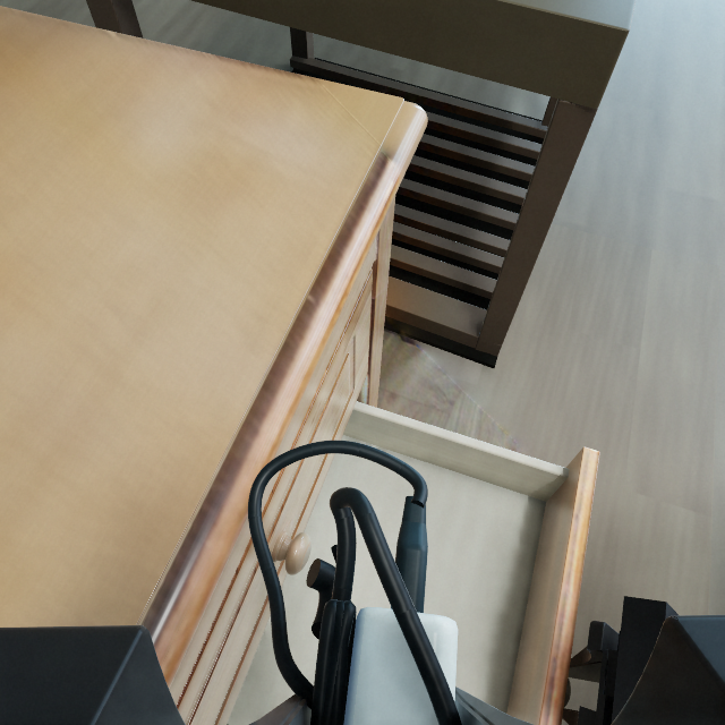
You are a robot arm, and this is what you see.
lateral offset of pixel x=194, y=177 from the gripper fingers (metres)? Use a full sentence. Lining my fingers up with pixel x=194, y=177 takes a sideways move of 0.093 m to the left.
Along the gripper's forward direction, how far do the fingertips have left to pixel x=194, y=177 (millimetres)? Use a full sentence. The fingertips would draw level with pixel x=194, y=177 after a forward move of 236 mm.
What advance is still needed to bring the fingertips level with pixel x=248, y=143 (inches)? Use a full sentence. The forward offset of pixel x=248, y=143 from the gripper's fingertips along the approach axis is 10.2 in.
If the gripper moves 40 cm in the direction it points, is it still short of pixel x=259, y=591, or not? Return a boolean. false
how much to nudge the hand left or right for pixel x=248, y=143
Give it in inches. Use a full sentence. The TCP must translate sideways to align with pixel x=248, y=143, by 2.6 in to the left.
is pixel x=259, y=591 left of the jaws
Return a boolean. true
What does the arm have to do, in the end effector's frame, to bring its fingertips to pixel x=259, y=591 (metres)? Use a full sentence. Measured from the fingertips in the end effector's frame, pixel x=259, y=591 lies 0.068 m to the left, 0.147 m down and 0.200 m forward.
